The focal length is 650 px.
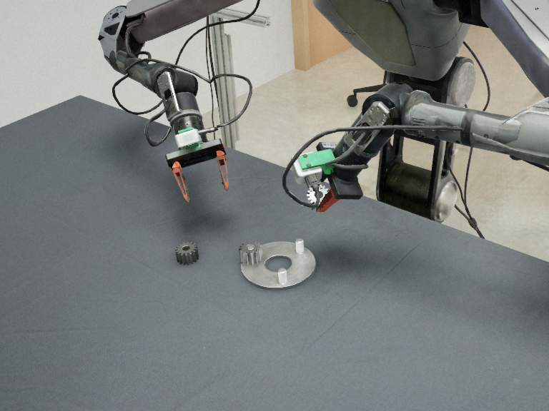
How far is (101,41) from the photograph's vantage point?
55.37 inches

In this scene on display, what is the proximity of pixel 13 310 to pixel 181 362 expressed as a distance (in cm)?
34.8

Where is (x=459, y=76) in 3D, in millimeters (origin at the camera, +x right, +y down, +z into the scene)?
(418, -292, 1477)

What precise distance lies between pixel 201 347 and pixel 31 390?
0.867ft

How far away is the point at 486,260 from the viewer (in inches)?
46.25

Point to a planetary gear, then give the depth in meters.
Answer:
[246,258], 1.200 meters

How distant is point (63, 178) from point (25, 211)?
146mm

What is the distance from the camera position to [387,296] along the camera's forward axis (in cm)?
111.2

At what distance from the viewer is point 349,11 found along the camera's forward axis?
50.41 inches

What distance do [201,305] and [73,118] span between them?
37.18 inches

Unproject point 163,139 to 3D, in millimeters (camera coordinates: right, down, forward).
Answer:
(-210, -125, 1230)

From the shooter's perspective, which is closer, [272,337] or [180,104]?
[272,337]

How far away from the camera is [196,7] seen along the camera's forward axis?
1.40 meters

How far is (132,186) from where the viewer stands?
4.903ft

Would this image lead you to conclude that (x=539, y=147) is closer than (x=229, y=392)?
Yes

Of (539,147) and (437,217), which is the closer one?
(539,147)

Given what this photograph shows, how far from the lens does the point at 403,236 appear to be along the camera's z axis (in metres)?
1.25

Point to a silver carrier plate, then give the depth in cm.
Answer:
(302, 262), 119.6 cm

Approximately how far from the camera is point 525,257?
3.845 feet
